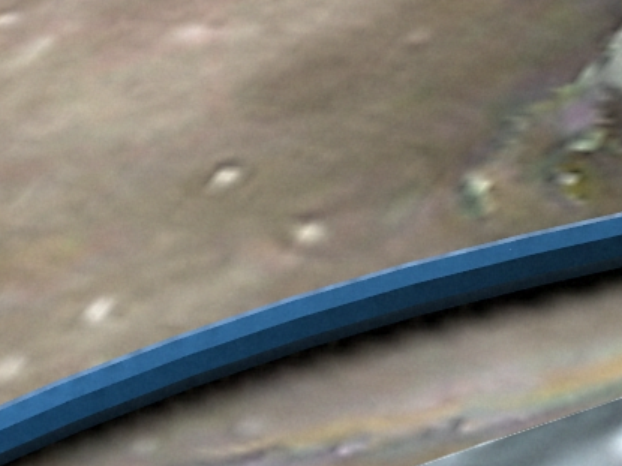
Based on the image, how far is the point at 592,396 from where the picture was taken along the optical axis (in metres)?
0.227

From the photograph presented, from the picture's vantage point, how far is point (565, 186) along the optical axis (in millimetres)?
257

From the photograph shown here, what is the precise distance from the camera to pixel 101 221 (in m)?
0.268

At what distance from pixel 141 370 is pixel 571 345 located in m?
0.041

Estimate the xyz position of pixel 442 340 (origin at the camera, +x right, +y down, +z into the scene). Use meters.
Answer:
(0.013, 0.011, 0.238)

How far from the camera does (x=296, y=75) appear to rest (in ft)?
0.942

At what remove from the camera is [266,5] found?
30.3 cm

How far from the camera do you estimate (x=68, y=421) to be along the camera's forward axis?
0.233 meters

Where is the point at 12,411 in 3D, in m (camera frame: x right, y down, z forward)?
(-0.028, 0.017, 0.232)

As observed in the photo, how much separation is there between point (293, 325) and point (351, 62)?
0.058 meters

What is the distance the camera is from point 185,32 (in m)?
0.301

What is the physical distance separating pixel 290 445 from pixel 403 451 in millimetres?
11

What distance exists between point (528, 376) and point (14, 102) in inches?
3.51

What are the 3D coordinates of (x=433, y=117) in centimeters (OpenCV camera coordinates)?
(1.4, -1.3, 27.4)

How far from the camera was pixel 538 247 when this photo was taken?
0.239 m

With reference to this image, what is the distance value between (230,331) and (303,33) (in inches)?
2.67

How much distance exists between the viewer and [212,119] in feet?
0.926
